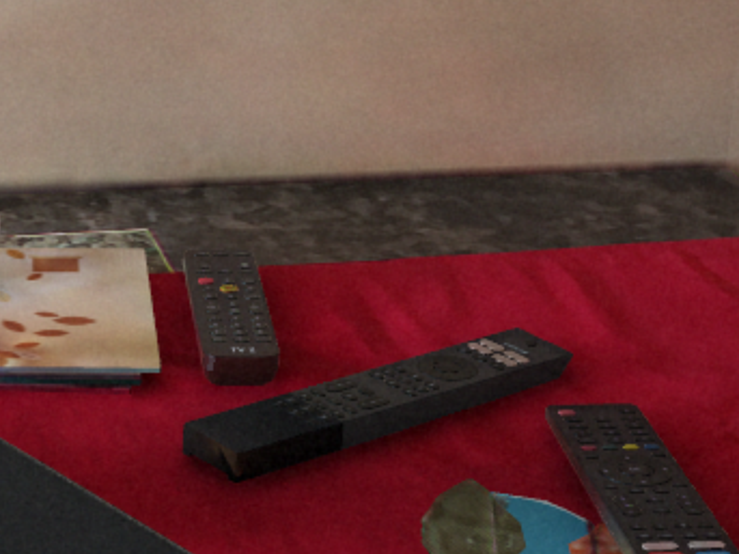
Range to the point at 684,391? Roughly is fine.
The depth of the point at 684,391 is 1.5 m.
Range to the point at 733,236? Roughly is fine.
The depth of the point at 733,236 is 1.7 m.
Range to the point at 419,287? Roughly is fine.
The depth of the point at 419,287 is 1.6 m.
